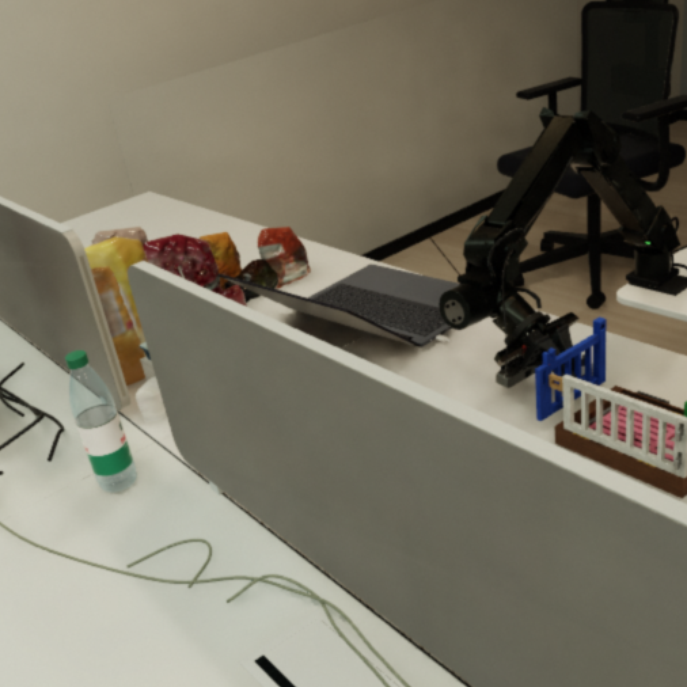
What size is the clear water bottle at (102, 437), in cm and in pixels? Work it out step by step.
Physical size ≈ 22.7 cm
Opposite edges: (74, 351), (120, 490)
Apparent size = √((120 - 74)² + (490 - 351)²) = 146 px
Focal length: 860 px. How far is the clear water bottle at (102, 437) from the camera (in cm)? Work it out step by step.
Depth = focal length × physical size / apparent size = 860 × 22.7 / 146 = 133.7 cm
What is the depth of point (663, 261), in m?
1.551
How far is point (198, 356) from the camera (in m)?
1.091
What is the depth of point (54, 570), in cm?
117.4
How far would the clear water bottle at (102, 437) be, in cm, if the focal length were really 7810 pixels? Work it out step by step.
Depth = focal length × physical size / apparent size = 7810 × 22.7 / 146 = 1214.3 cm
